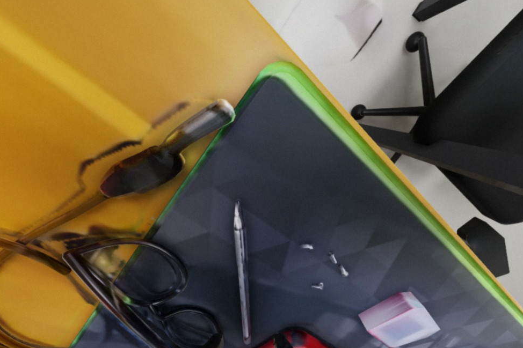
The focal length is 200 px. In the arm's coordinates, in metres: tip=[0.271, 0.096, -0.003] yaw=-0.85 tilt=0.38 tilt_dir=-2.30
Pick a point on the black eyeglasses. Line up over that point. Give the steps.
Black eyeglasses: at (109, 300)
Where the gripper would land: (250, 271)
Error right in the image: about -0.092 m
Error up in the image: about 0.003 m
Image right, in the arm's axes = (cos(yaw), sin(yaw)) = (cos(-0.85), sin(-0.85)) = (0.660, -0.751)
Image up, in the arm's axes = (-sin(yaw), cos(yaw)) = (0.751, 0.660)
Move = error right * image right + error up * image up = -0.092 * (0.660, -0.751) + 0.003 * (0.751, 0.660) = (-0.058, 0.071) m
Target = tip + move = (0.271, 0.096) + (-0.058, 0.071) = (0.213, 0.167) m
Length of the move = sqrt((-0.058)^2 + 0.071^2) = 0.092 m
Lined up to begin with (within 0.02 m)? 0.092 >= 0.02, so no
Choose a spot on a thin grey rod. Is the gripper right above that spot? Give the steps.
Thin grey rod: at (244, 288)
Where the gripper would land: (250, 271)
Error right in the image: about -0.006 m
Error up in the image: about -0.012 m
Image right, in the arm's axes = (cos(yaw), sin(yaw)) = (cos(-0.85), sin(-0.85)) = (0.660, -0.751)
Image up, in the arm's axes = (-sin(yaw), cos(yaw)) = (0.751, 0.660)
Move = error right * image right + error up * image up = -0.006 * (0.660, -0.751) + (-0.012) * (0.751, 0.660) = (-0.013, -0.003) m
Target = tip + move = (0.271, 0.096) + (-0.013, -0.003) = (0.258, 0.093) m
Length of the move = sqrt((-0.013)^2 + (-0.003)^2) = 0.013 m
Lined up (within 0.02 m)? 0.013 < 0.02, so yes
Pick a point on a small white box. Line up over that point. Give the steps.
Small white box: at (402, 324)
Where the gripper would land: (250, 271)
Error right in the image: about 0.130 m
Error up in the image: about -0.054 m
Image right, in the arm's axes = (cos(yaw), sin(yaw)) = (cos(-0.85), sin(-0.85)) = (0.660, -0.751)
Image up, in the arm's axes = (-sin(yaw), cos(yaw)) = (0.751, 0.660)
Move = error right * image right + error up * image up = 0.130 * (0.660, -0.751) + (-0.054) * (0.751, 0.660) = (0.045, -0.133) m
Target = tip + move = (0.271, 0.096) + (0.045, -0.133) = (0.316, -0.037) m
Length of the move = sqrt(0.045^2 + (-0.133)^2) = 0.140 m
Lined up to begin with (within 0.02 m)? 0.140 >= 0.02, so no
